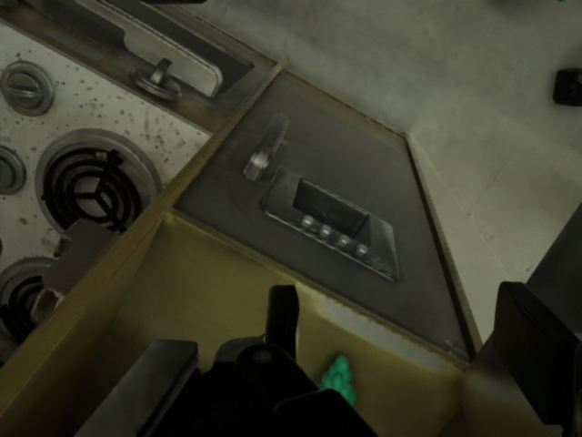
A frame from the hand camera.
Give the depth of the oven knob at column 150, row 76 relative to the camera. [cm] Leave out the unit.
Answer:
57.1
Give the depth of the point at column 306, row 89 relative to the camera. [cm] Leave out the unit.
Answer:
100.0
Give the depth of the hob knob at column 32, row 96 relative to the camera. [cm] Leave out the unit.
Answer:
54.0
